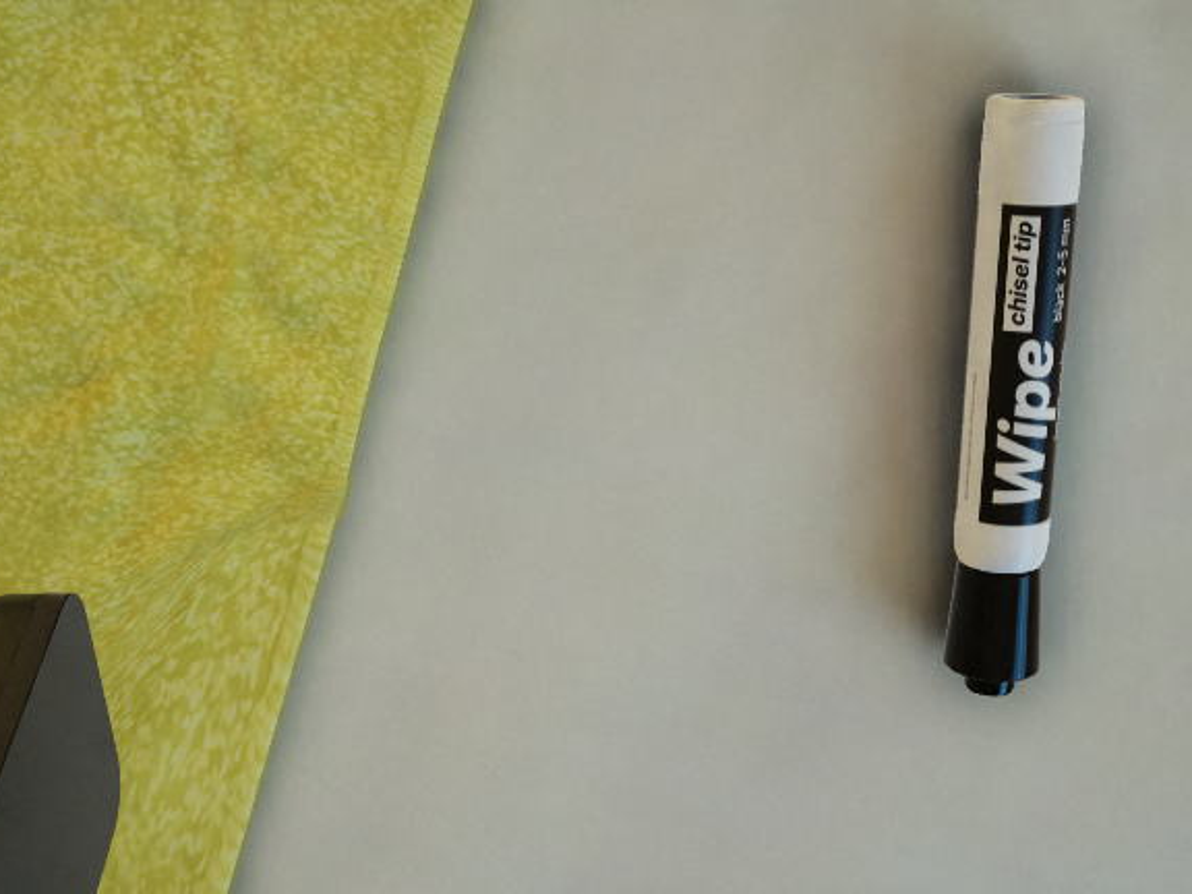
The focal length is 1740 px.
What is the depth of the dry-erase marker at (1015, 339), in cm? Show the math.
Real size ≈ 9.3 cm
Endpoints: (996, 573), (1036, 93)
Size in the image = sqrt((1036 - 996)^2 + (573 - 93)^2) = 482 px
Depth = focal length * real size / size in the image = 1740 * 9.3 / 482 = 33.6 cm
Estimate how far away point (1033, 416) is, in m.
0.336
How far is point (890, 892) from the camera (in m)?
0.387
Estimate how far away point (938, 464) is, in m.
0.359
